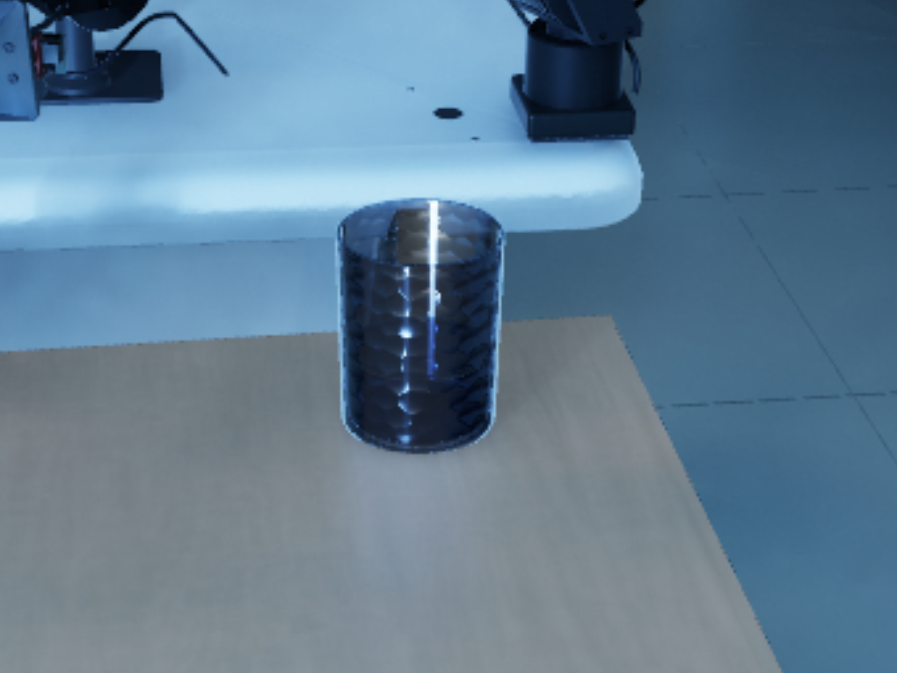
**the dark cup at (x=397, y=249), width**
Approximately 2.9 inches

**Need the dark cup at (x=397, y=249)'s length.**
Approximately 4.8 inches

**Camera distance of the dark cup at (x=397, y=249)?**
Approximately 43.7 inches

